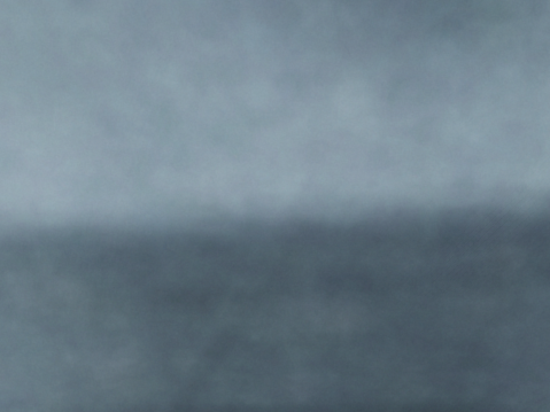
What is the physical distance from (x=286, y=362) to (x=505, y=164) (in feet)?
0.292

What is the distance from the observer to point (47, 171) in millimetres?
202

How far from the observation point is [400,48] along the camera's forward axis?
0.583 feet

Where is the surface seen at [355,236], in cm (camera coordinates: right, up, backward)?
(2.1, -0.8, -20.8)

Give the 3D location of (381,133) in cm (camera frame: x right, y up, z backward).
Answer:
(2.6, 1.8, -19.0)

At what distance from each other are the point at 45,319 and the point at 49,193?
4.4 centimetres

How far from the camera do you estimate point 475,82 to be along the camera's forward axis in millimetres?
181

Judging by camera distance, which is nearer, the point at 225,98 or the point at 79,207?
the point at 225,98

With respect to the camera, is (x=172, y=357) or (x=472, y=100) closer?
(x=472, y=100)

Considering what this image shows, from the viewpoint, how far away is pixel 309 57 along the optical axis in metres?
0.180

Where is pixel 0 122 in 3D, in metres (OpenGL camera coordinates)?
(-0.066, 0.020, -0.194)

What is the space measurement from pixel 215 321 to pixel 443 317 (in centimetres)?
6.5

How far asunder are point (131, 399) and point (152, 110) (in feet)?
0.335

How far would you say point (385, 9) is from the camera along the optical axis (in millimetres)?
173

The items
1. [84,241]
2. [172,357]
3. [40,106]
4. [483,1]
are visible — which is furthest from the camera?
[172,357]

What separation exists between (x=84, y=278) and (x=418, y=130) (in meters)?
0.100

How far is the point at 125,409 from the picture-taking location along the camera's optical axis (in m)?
0.251

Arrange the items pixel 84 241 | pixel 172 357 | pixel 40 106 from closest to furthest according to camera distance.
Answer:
1. pixel 40 106
2. pixel 84 241
3. pixel 172 357

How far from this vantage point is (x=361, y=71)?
181 millimetres

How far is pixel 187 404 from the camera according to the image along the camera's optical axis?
24.8 cm

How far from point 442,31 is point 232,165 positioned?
6.1 centimetres

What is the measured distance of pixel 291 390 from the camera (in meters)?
0.243
